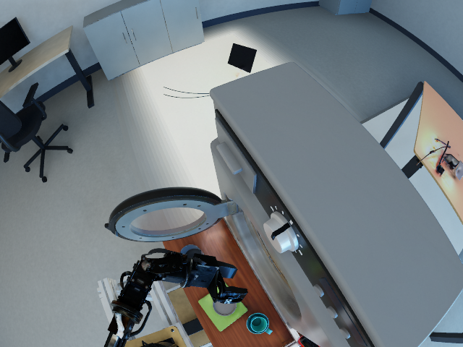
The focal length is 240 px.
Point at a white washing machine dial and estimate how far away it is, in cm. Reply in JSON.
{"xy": [281, 225], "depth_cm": 23.9}
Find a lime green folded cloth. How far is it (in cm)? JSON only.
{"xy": [208, 303], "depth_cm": 58.6}
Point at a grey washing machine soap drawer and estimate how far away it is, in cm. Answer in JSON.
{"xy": [226, 147], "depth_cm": 31.0}
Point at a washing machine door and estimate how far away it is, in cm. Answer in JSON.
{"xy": [128, 217], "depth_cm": 41.0}
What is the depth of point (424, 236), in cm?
18.5
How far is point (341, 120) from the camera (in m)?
0.261
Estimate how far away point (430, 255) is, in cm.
17.4
